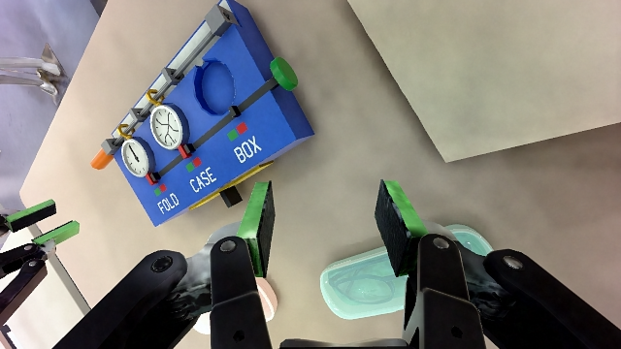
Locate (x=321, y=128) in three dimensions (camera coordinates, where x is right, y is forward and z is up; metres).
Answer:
(0.011, 0.227, 0.046)

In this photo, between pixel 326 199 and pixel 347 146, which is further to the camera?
pixel 326 199

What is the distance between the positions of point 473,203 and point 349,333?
0.212m

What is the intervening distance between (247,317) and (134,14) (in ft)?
1.246

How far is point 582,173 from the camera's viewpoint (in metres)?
0.162

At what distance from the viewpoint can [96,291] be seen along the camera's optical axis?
538 millimetres

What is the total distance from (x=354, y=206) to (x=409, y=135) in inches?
3.42

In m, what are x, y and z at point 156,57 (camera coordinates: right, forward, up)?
(-0.191, 0.284, 0.145)

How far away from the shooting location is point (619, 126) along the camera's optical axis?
15.0 cm

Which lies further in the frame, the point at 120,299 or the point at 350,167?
the point at 350,167

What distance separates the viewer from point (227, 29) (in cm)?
18.9

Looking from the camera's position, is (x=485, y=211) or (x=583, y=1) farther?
(x=485, y=211)

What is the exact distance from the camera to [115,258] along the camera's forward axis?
0.459m

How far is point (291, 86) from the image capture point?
0.589 ft

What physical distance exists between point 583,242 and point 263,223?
0.788 ft

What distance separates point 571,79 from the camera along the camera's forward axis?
103mm

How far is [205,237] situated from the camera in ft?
1.106
